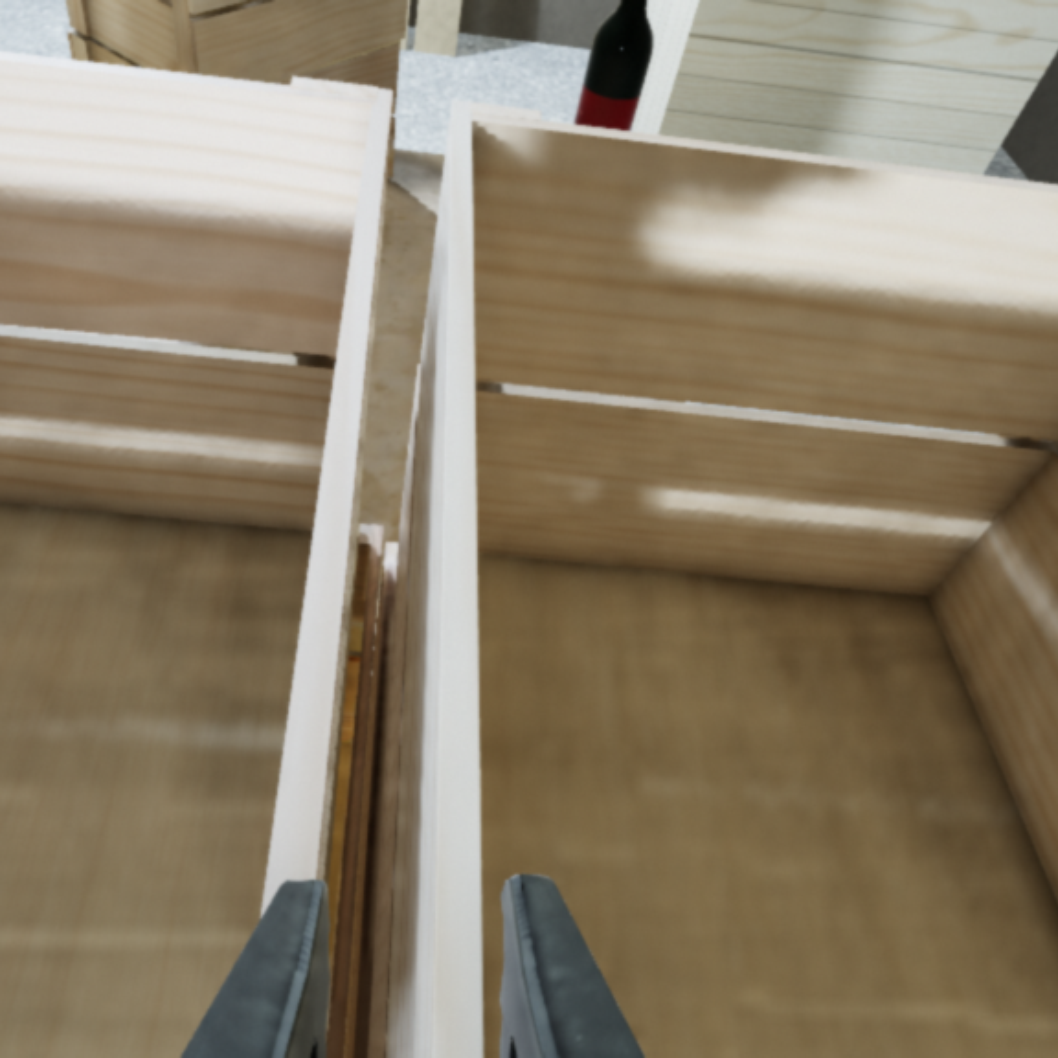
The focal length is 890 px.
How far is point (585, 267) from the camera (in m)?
0.342
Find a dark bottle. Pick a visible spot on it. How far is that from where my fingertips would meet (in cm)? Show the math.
Where the fingertips would meet: at (415, 911), depth ~ 9.9 cm
Dark bottle: at (603, 85), depth ~ 108.6 cm
Ahead = object depth - fingertip depth = 108.6 - 9.9 = 98.7 cm
Right of the fingertips ~ 21.3 cm
Down from the fingertips ~ -58.3 cm
Straight-line distance = sqrt(ahead**2 + right**2 + down**2) = sqrt(98.7**2 + 21.3**2 + (-58.3)**2) = 116.6 cm
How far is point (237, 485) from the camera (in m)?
0.446
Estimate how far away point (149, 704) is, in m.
0.394
